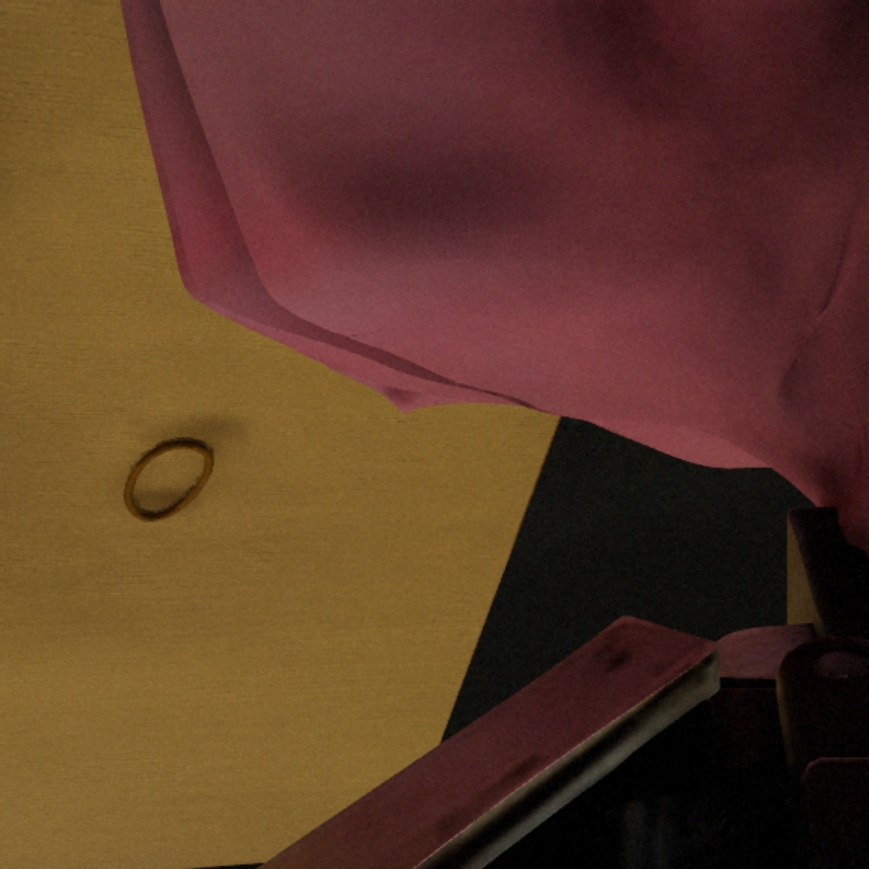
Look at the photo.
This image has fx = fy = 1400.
- Which way to the rubber band from the tool tip, left or right?
= left
- Estimate how much forward motion is left before the fingertips draw level with the rubber band. Answer in inches. Number only.
= 11.2
